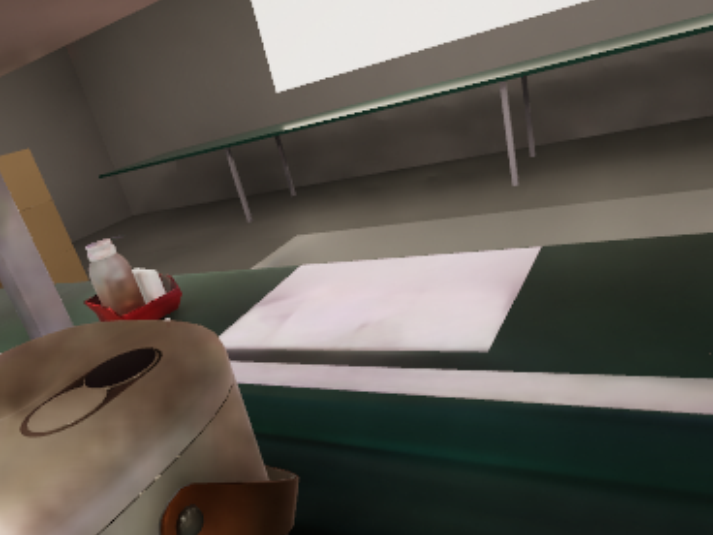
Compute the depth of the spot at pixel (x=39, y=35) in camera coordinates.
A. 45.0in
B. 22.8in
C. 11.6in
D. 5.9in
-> B. 22.8in
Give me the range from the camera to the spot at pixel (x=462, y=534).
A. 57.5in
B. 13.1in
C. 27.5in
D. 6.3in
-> B. 13.1in
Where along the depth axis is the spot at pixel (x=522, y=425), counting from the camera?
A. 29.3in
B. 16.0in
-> B. 16.0in
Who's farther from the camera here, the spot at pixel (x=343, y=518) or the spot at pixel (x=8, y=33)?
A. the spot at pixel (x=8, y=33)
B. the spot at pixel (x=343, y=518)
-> A. the spot at pixel (x=8, y=33)
